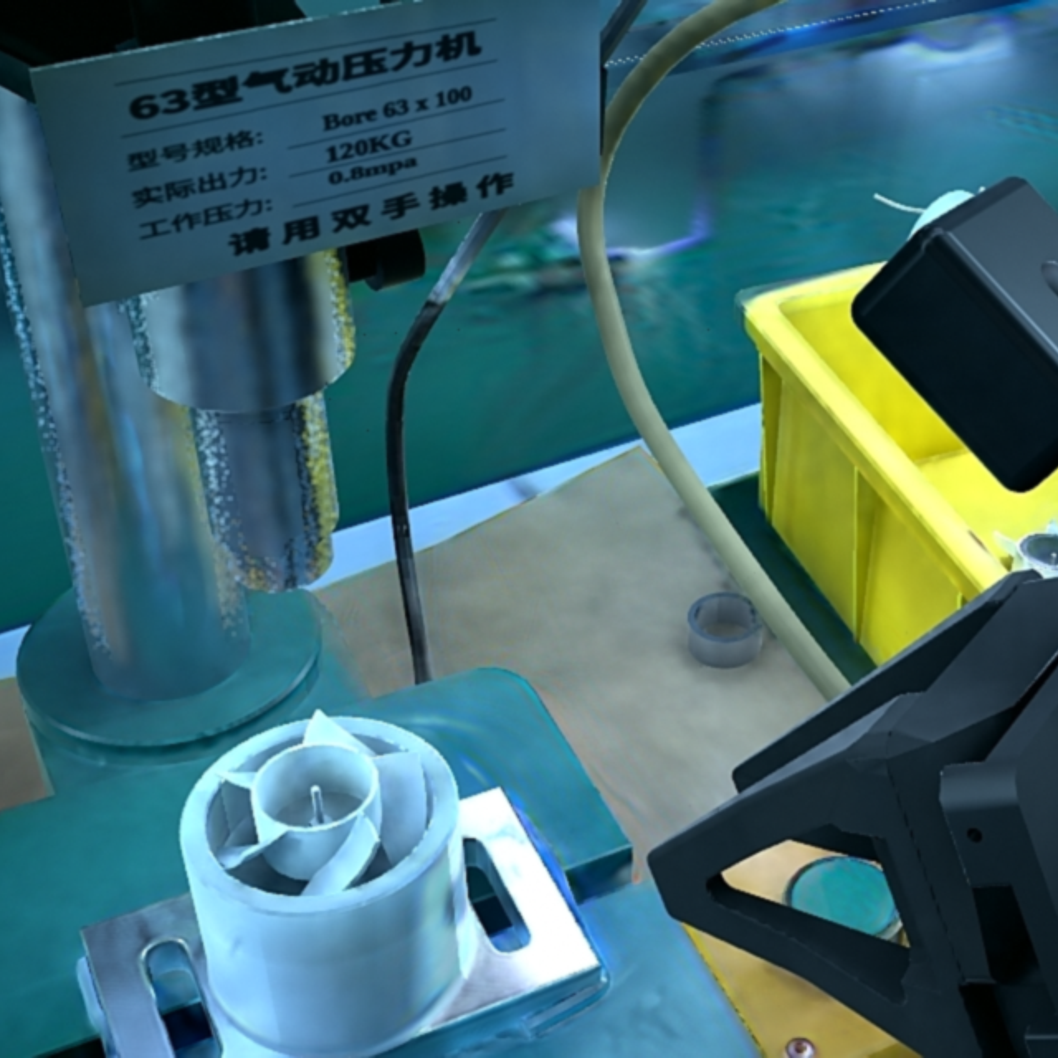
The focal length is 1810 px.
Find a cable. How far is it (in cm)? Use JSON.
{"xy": [415, 635], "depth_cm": 55.1}
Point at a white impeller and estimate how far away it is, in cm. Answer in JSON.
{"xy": [371, 800], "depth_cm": 36.9}
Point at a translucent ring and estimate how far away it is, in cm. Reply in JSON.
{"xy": [738, 614], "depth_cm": 58.0}
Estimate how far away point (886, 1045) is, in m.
0.40
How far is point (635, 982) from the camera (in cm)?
41.5
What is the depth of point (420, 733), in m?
0.48
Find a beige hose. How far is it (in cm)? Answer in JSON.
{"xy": [700, 496], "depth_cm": 46.8}
